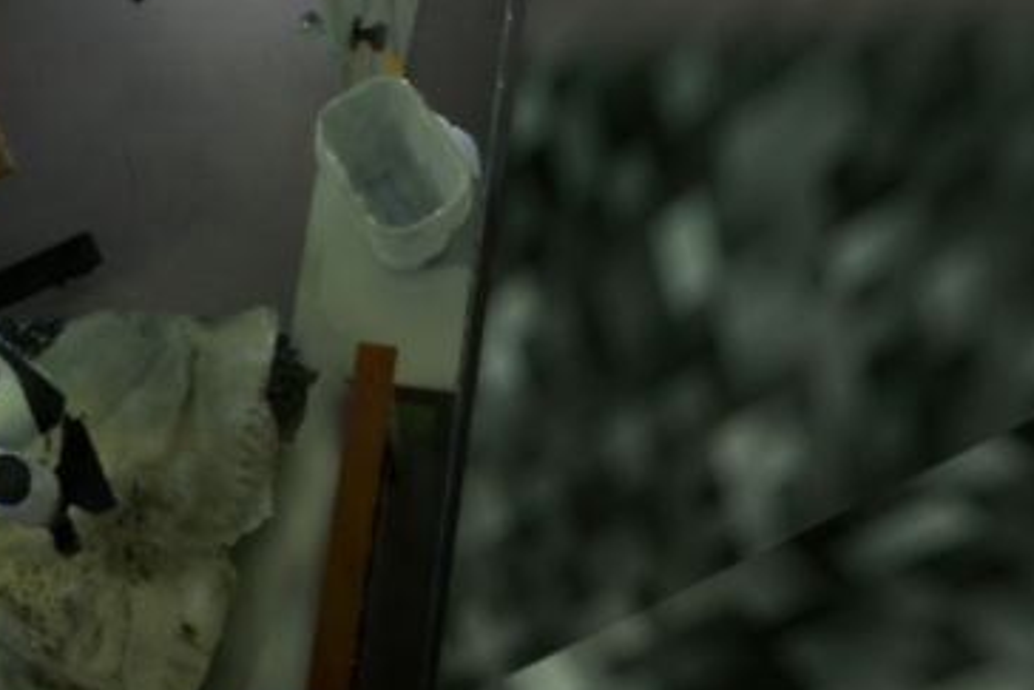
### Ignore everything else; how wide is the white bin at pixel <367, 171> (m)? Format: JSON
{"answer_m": 0.20}

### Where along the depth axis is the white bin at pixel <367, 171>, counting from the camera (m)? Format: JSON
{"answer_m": 2.49}

